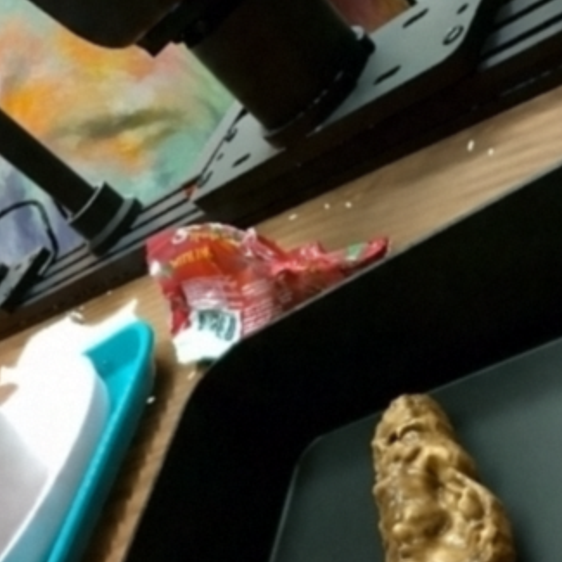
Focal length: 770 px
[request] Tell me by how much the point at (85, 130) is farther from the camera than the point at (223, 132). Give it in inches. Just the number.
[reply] 41.0
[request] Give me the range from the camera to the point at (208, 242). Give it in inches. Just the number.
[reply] 13.9
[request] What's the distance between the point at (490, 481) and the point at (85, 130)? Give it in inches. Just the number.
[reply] 57.5
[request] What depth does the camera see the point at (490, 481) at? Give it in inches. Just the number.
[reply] 7.3
